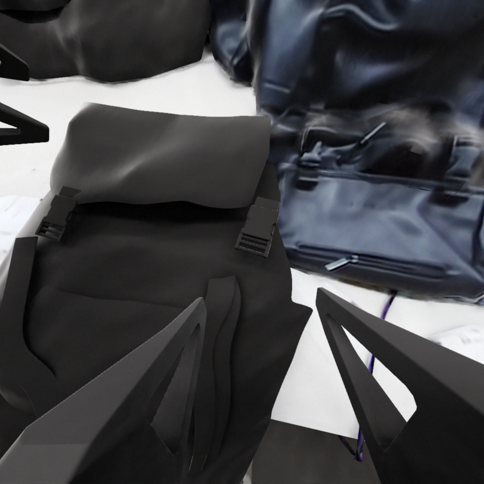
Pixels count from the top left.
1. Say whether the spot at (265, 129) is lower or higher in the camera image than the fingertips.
In the camera image, the spot at (265, 129) appears higher than the fingertips.
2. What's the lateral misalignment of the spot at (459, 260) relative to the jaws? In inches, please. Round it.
About 10 in to the right.
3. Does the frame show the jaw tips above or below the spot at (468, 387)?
The jaw tips appear above the spot at (468, 387) in the frame.
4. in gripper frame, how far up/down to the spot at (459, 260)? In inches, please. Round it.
Move the gripper 1 in down.
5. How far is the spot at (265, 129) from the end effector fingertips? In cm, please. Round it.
The spot at (265, 129) is 21 cm away.
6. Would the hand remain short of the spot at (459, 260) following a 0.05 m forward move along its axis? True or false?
true
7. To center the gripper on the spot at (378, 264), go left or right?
That's right.
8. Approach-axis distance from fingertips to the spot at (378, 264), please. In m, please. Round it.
Approx. 0.11 m.
